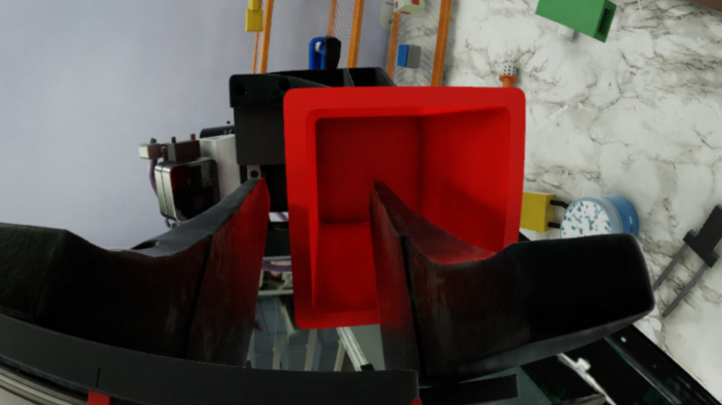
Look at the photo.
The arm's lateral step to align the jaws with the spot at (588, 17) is 15.9 cm right.
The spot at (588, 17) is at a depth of 18.2 cm.
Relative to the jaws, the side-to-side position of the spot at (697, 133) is 32.8 cm right.
